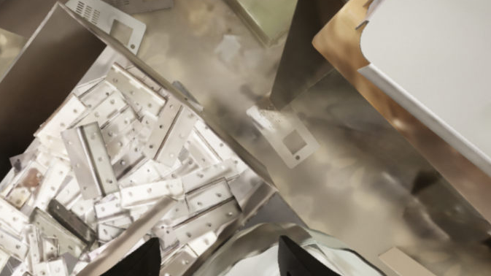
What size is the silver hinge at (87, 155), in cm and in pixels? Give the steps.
Actual size ≈ 7.1 cm
Endpoints: (78, 126), (101, 196)
Apparent size = √((101 − 78)² + (196 − 126)²) = 74 px
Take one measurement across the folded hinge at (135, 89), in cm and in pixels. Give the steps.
Actual size ≈ 7.2 cm
Endpoints: (109, 70), (162, 108)
Apparent size = √((162 − 109)² + (108 − 70)²) = 65 px
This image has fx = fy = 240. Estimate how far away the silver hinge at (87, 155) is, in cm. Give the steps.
Distance from the camera = focal length × actual size ÷ apparent size = 240 × 7.1 ÷ 74 = 23.0 cm
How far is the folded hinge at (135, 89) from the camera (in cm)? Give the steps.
Distance from the camera = focal length × actual size ÷ apparent size = 240 × 7.2 ÷ 65 = 26.6 cm
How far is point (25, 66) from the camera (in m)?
0.223
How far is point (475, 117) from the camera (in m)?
0.091
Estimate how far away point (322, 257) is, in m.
0.254
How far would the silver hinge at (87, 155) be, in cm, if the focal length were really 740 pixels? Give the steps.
Distance from the camera = focal length × actual size ÷ apparent size = 740 × 7.1 ÷ 74 = 71.0 cm
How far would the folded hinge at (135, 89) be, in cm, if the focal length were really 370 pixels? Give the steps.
Distance from the camera = focal length × actual size ÷ apparent size = 370 × 7.2 ÷ 65 = 41.0 cm
